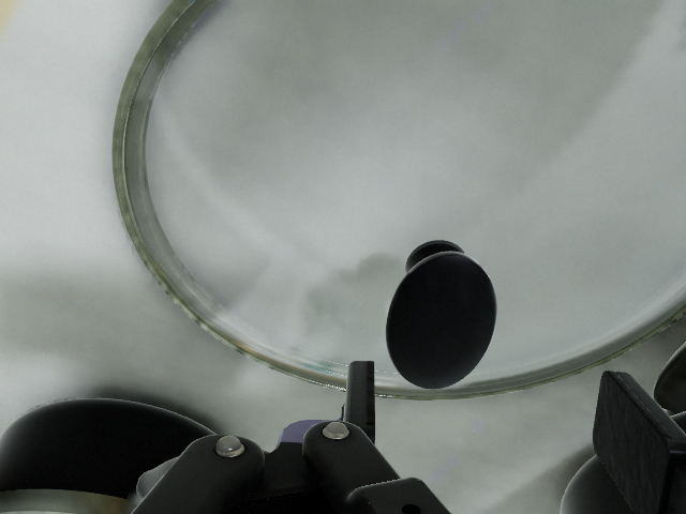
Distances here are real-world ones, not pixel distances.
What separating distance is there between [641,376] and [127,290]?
24.4 centimetres

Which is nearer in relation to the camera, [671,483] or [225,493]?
[225,493]

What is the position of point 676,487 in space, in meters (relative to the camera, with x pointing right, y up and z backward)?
(0.064, -0.044, -0.124)

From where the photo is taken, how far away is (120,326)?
0.31 metres

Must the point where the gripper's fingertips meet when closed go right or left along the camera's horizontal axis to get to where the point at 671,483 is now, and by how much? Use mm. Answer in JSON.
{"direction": "right", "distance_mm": 28}

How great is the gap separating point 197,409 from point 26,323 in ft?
0.33

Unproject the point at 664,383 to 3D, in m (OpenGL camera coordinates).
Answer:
(0.126, -0.050, -0.254)

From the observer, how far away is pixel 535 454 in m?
0.37

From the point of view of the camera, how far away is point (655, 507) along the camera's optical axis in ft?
0.42

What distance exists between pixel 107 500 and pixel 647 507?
24.6cm

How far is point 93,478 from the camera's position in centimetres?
30.7

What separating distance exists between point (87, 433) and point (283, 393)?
0.10 m

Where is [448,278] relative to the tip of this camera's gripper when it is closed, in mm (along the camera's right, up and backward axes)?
(-6, 29, -16)

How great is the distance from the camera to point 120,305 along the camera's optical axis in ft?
0.97

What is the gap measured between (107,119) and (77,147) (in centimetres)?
1.9

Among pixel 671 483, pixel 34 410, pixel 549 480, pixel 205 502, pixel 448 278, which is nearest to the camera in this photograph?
pixel 205 502

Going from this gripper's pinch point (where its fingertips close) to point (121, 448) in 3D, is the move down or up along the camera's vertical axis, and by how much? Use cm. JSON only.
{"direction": "down", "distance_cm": 5.9}

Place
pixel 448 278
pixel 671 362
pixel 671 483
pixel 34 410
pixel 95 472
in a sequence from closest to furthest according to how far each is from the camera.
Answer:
1. pixel 671 483
2. pixel 448 278
3. pixel 671 362
4. pixel 95 472
5. pixel 34 410

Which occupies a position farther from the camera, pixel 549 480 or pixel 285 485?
pixel 549 480

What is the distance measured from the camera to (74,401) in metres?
0.34

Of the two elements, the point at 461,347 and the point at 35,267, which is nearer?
the point at 461,347

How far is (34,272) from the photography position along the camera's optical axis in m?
0.28

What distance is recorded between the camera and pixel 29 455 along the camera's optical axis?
319 millimetres

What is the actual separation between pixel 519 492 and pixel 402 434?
0.10 metres

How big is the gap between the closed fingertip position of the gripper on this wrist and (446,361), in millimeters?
40

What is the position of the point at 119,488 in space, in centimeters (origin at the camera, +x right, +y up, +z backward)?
(-10.6, -11.0, -30.7)

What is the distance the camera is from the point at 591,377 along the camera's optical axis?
1.031 ft
